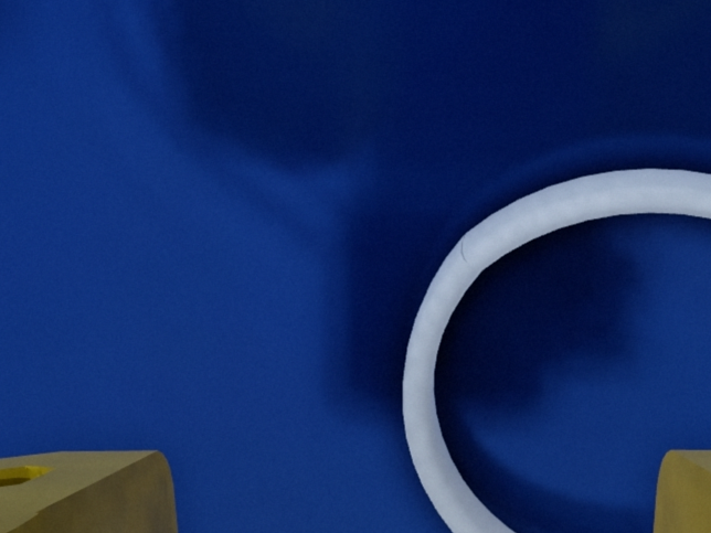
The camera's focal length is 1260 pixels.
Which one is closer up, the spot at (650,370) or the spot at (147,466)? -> Checking the spot at (650,370) against the spot at (147,466), the one with less depth is the spot at (147,466).
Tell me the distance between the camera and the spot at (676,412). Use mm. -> The camera is separated from the spot at (676,412) by 111 mm.
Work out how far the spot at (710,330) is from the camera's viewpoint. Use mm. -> The spot at (710,330) appears at a camera distance of 107 mm.
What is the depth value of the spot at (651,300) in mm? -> The spot at (651,300) appears at a camera distance of 106 mm.
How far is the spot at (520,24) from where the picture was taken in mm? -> The spot at (520,24) appears at a camera distance of 97 mm.
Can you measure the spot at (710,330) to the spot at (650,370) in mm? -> The real-world distance between the spot at (710,330) and the spot at (650,370) is approximately 6 mm.
